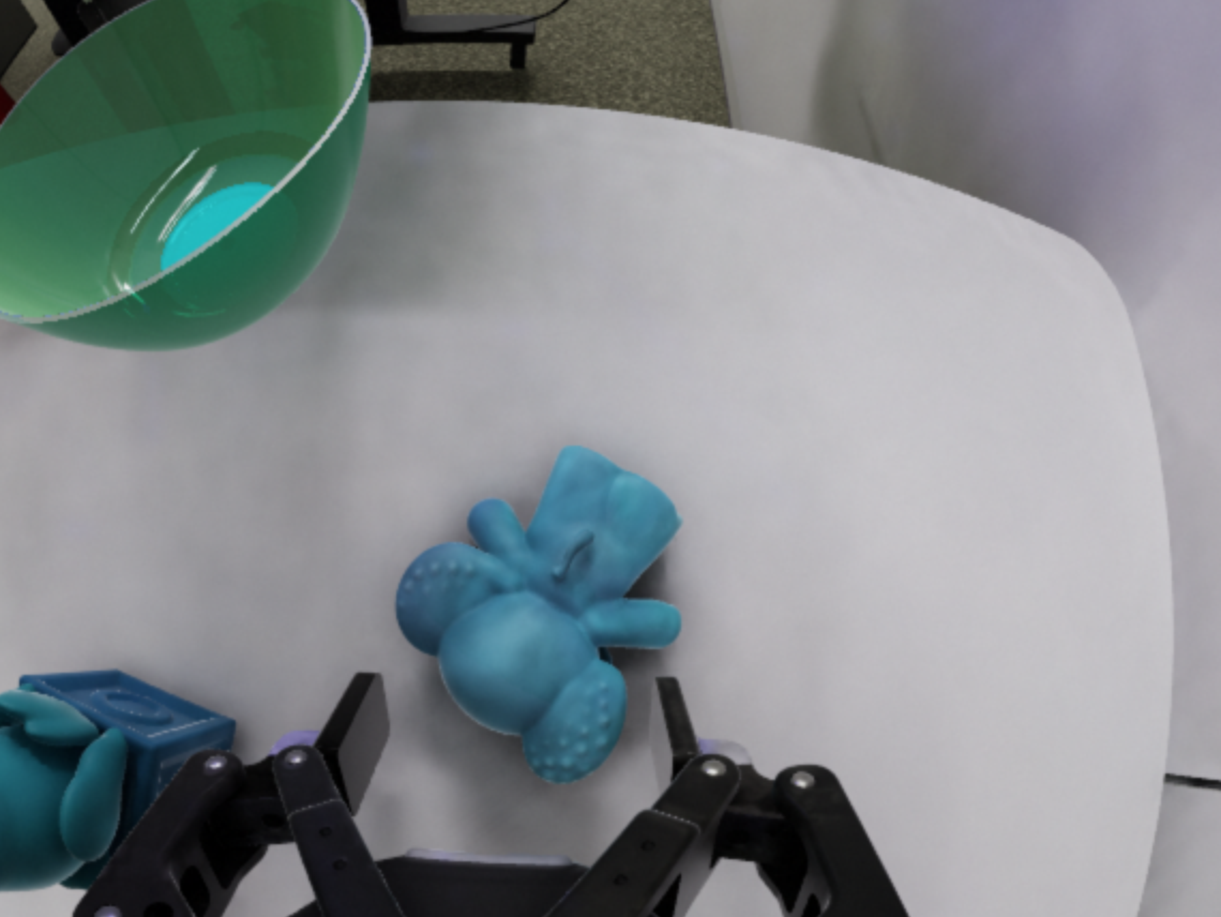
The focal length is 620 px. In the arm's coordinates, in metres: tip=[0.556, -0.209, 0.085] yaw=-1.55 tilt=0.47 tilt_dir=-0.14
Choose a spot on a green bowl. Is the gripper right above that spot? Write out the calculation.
Green bowl: at (249, 103)
Going straight down, the gripper lands at: (517, 683)
Error right in the picture ≈ -0.119 m
Error up in the picture ≈ 0.217 m
Picture right, in the arm's axes = (cos(yaw), sin(yaw)) = (cos(-1.55), sin(-1.55)) = (0.021, -1.000)
Picture up, in the arm's axes = (-sin(yaw), cos(yaw)) = (1.000, 0.021)
Move = error right · picture right + error up · picture up = -0.119 · (0.021, -1.000) + 0.217 · (1.000, 0.021) = (0.215, 0.124) m
Goal = tip + move = (0.556, -0.209) + (0.215, 0.124) = (0.771, -0.085) m
Length of the move = √(0.215² + 0.124²) = 0.248 m
Lined up (within 0.02 m)? 0.248 ≥ 0.02, so no
